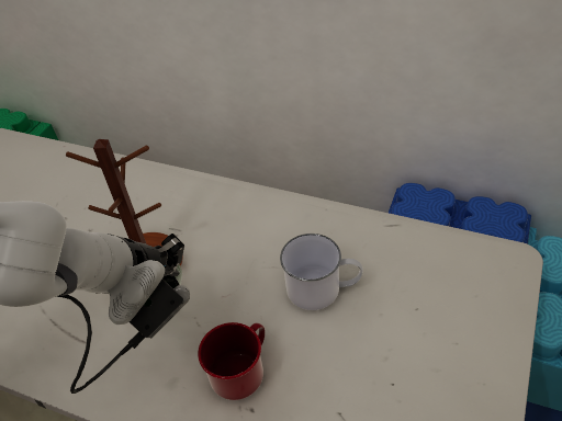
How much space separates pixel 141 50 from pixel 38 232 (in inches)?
36.49

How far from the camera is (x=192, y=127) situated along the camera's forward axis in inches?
59.28

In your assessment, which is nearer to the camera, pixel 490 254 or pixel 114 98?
pixel 490 254

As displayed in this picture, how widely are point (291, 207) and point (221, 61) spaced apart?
1.228ft

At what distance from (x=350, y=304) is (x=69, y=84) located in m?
1.008

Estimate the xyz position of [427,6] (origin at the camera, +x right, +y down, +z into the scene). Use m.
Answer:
(0.264, -0.369, 1.042)

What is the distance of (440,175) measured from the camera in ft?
4.288

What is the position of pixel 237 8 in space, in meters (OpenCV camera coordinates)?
(-0.090, -0.419, 1.197)

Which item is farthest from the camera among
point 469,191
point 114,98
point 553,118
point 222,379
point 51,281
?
point 114,98

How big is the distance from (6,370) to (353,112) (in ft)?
2.802

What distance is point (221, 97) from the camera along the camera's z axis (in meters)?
1.391

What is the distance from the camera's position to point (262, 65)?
1276mm

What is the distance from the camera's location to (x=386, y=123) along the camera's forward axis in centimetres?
126.0

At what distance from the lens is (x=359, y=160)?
136.7 cm

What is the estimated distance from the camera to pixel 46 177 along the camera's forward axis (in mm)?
1381

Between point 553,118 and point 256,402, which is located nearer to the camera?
point 256,402

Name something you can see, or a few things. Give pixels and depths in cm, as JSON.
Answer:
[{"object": "white mug", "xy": [308, 263], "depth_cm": 110.8}, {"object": "red mug", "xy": [238, 371], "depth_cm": 98.1}, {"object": "brown wooden mug tree", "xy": [112, 180], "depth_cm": 97.4}]

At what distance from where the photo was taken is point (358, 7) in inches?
43.08
